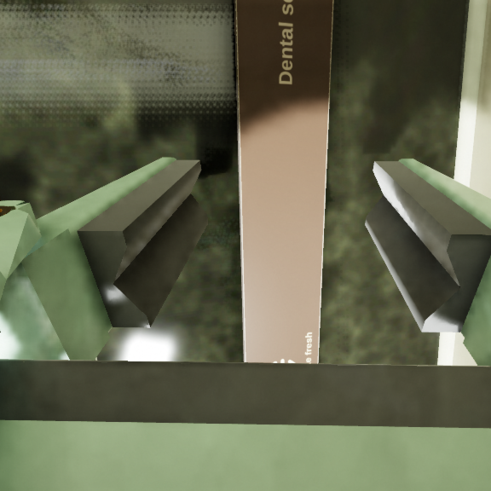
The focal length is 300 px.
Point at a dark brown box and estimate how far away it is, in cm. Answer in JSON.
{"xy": [280, 46], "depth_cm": 9.6}
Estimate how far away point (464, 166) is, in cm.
13.6
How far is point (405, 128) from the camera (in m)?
0.13
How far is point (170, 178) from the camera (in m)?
0.07
